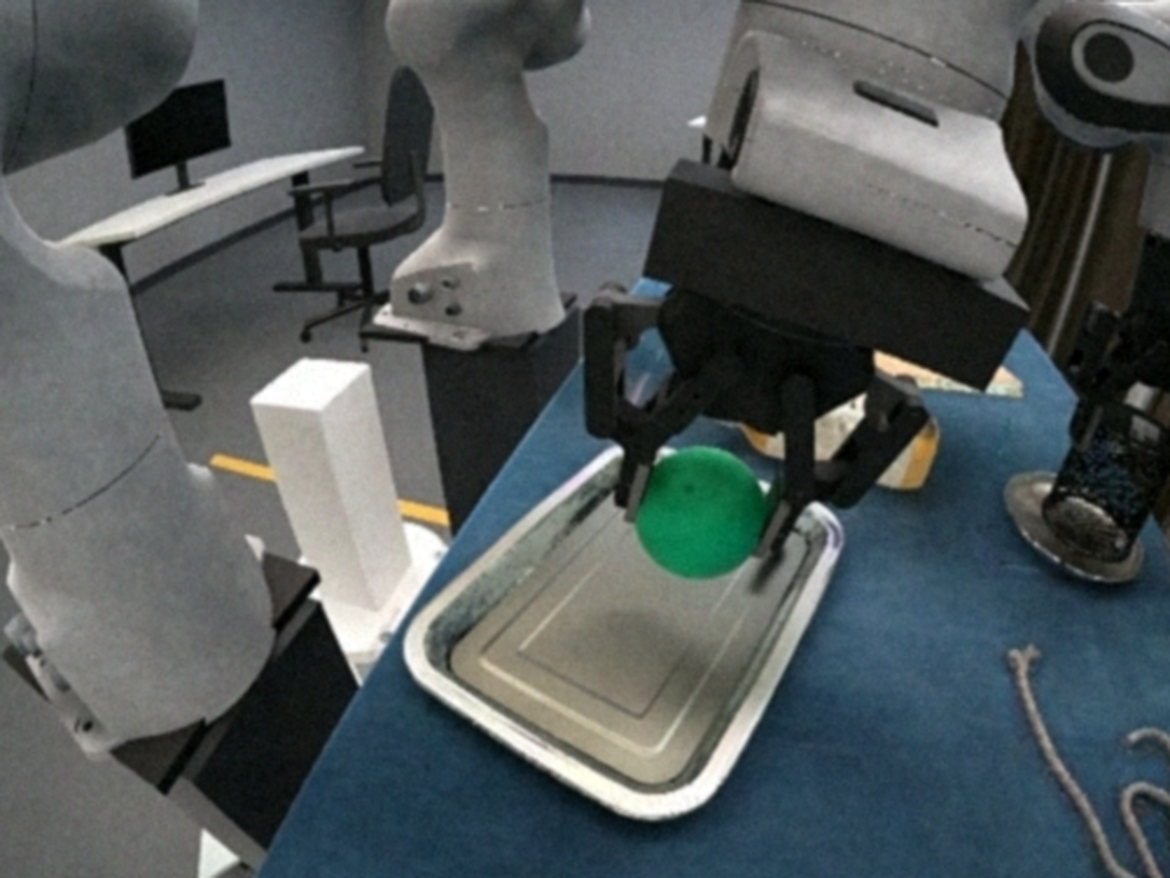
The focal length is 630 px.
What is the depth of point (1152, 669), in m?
0.33
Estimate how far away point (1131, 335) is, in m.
0.32
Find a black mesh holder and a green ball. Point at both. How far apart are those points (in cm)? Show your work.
Black mesh holder: pixel (1157, 447), depth ≈ 34.0 cm
Green ball: pixel (694, 493), depth ≈ 26.1 cm
Offset in the image plane ≈ 34.1 cm
Depth offset = 34.0 - 26.1 = 7.9 cm
Straight-line distance = √(offset in the image plane² + depth offset²) = √(34.1² + 7.9²) = 35.0 cm
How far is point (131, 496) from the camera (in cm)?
21.1
